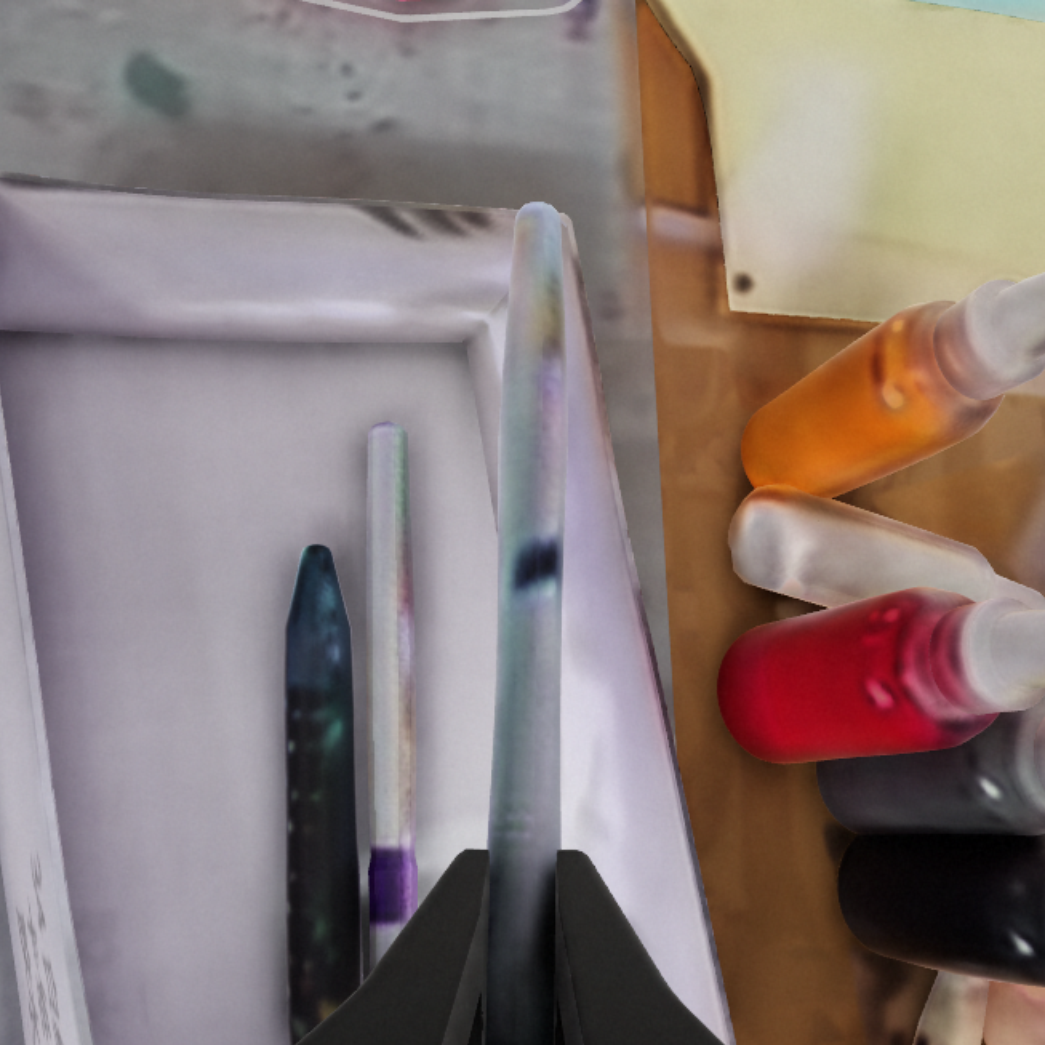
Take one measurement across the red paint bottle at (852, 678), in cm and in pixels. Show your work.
Physical size ≈ 3.3 cm
Edge pixels: (836, 606), (869, 756)
Apparent size = √((869 - 836)² + (756 - 606)²) = 154 px
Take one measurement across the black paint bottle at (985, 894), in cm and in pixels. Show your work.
Physical size ≈ 3.1 cm
Edge pixels: (985, 833), (987, 979)
Apparent size = √((987 - 985)² + (979 - 833)²) = 146 px
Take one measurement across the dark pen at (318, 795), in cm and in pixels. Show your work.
Physical size ≈ 1.4 cm
Edge pixels: (284, 796), (356, 794)
Apparent size = √((356 - 284)² + (796 - 794)²) = 72 px
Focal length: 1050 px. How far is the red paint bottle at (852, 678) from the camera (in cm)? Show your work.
Depth = focal length · physical size / apparent size = 1050 · 3.3 / 154 = 22.5 cm
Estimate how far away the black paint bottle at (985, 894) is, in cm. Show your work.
Depth = focal length · physical size / apparent size = 1050 · 3.1 / 146 = 22.3 cm
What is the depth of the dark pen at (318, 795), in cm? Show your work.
Depth = focal length · physical size / apparent size = 1050 · 1.4 / 72 = 20.4 cm
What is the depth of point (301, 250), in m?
0.193
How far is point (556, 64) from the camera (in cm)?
27.6
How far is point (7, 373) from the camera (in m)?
0.209
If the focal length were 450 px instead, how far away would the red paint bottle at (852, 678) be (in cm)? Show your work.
Depth = focal length · physical size / apparent size = 450 · 3.3 / 154 = 9.6 cm
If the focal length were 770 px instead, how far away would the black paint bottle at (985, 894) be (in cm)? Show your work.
Depth = focal length · physical size / apparent size = 770 · 3.1 / 146 = 16.3 cm
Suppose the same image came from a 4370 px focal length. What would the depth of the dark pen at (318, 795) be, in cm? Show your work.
Depth = focal length · physical size / apparent size = 4370 · 1.4 / 72 = 85.0 cm
